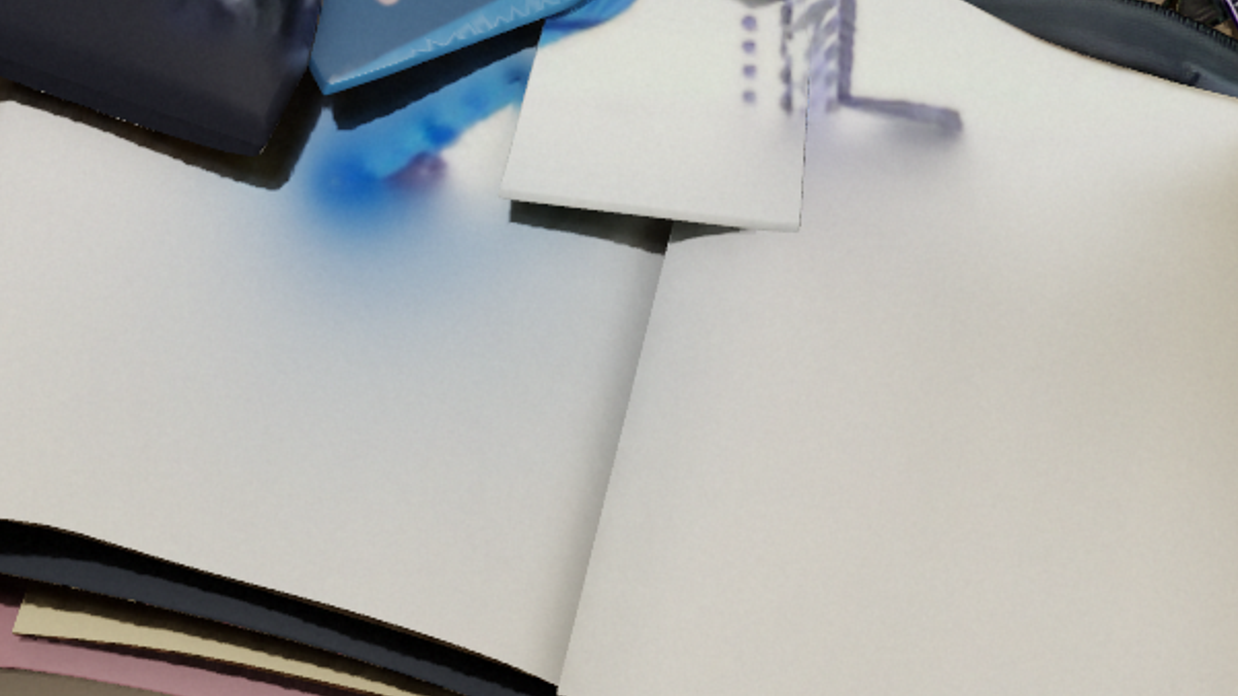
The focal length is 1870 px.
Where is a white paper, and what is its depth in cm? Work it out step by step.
Pixel: (682, 56)
Edges: (531, 70), (807, 96)
Span in pixels = √((807 - 531)² + (96 - 70)²) = 277 px
Actual span ≈ 6.1 cm
Distance = focal length × actual span / span in pixels = 1870 × 6.1 / 277 = 41.2 cm
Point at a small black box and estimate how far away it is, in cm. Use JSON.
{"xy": [36, 3], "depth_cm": 39.2}
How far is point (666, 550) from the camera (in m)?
0.380
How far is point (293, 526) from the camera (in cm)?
38.7
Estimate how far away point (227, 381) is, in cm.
39.7
